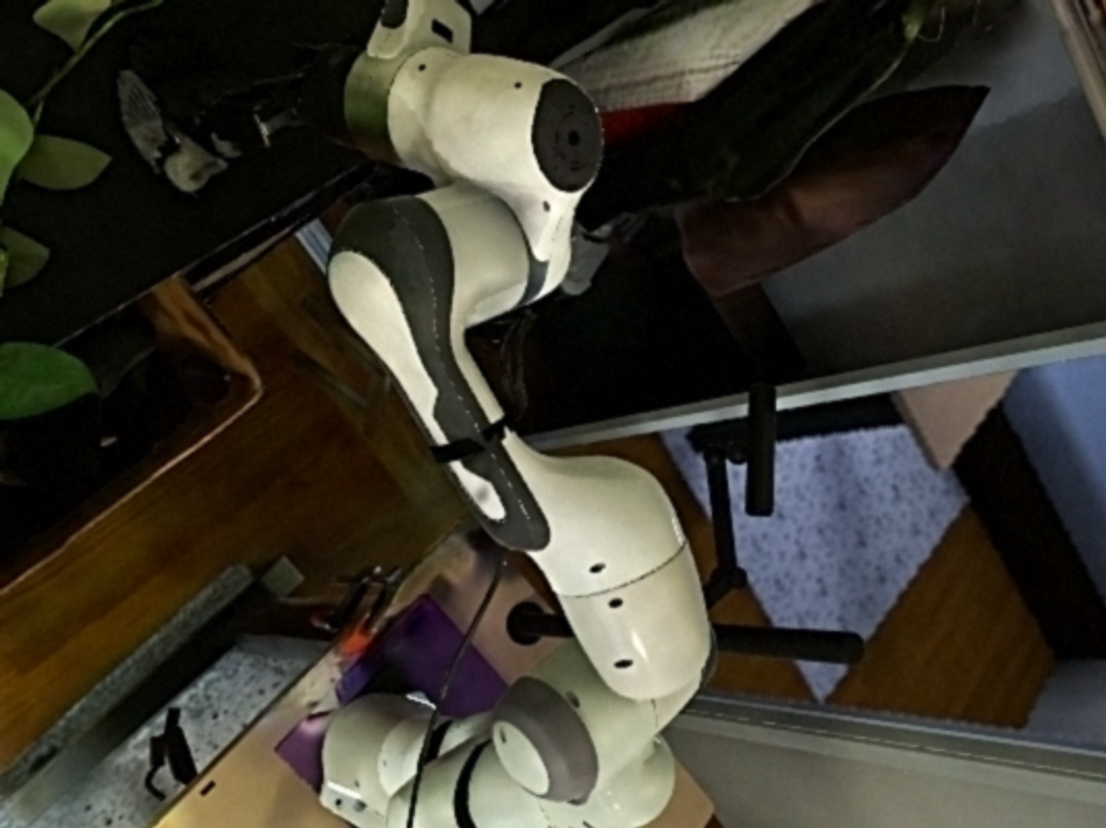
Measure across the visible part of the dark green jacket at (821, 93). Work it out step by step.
True size ≈ 9.3 cm
Edges: (800, 72), (844, 115)
Size in the image = √((844 - 800)² + (115 - 72)²) = 62 px
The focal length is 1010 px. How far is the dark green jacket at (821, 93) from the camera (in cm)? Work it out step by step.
Distance from the camera = focal length · true size / size in the image = 1010 · 9.3 / 62 = 151.5 cm
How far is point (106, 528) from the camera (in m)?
2.081
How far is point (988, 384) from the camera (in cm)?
145.4
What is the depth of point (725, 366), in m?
2.546
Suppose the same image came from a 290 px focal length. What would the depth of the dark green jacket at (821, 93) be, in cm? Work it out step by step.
Distance from the camera = focal length · true size / size in the image = 290 · 9.3 / 62 = 43.5 cm
